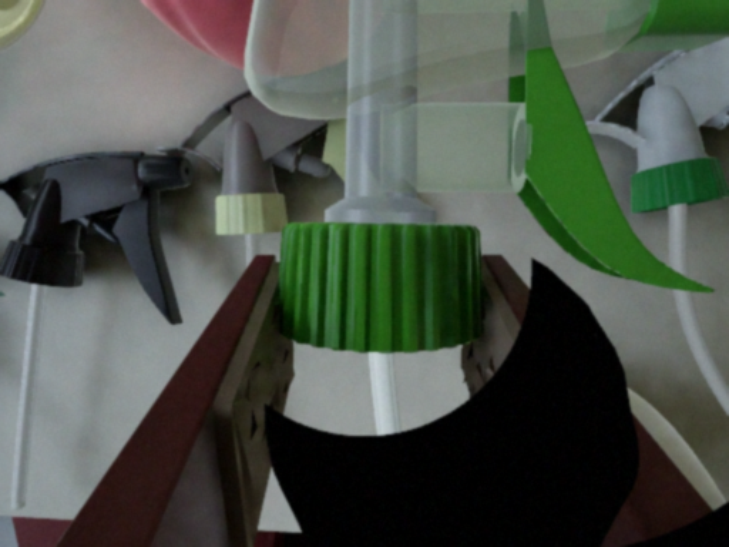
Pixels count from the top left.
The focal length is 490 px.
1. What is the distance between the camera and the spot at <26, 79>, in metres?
0.216 m
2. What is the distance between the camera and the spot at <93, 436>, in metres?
0.258 m
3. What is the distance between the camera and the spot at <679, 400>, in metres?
0.224 m
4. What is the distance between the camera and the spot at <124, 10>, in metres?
0.205 m
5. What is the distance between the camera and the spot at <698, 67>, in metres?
0.178 m
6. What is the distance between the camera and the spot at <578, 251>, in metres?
0.082 m
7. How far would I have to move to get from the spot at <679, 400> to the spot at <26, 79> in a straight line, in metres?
0.328 m
